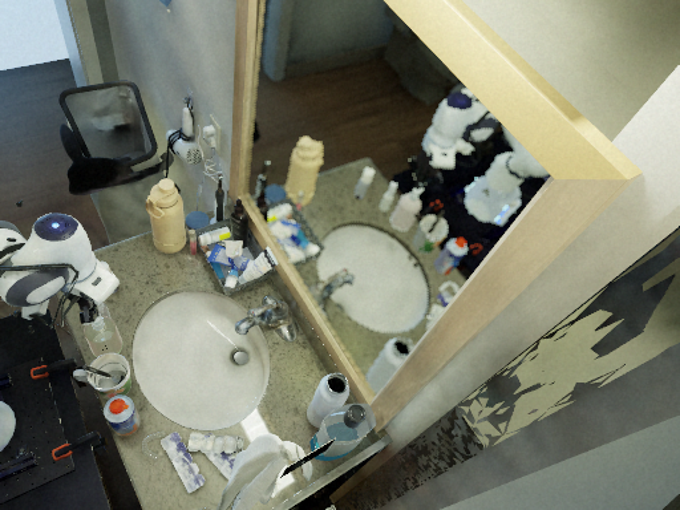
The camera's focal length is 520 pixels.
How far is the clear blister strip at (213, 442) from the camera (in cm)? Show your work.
True span ≈ 13.2 cm
Edge pixels: (188, 441), (242, 445)
Apparent span = √((242 - 188)² + (445 - 441)²) = 54 px
Distance = focal length · true span / apparent span = 520 · 13.2 / 54 = 127.1 cm
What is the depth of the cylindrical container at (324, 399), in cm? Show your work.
True span ≈ 6.8 cm
Edge pixels: (314, 394), (339, 406)
Apparent span = √((339 - 314)² + (406 - 394)²) = 28 px
Distance = focal length · true span / apparent span = 520 · 6.8 / 28 = 126.3 cm
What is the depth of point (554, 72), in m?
0.569
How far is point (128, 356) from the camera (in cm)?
137.2
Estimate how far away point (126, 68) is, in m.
2.291
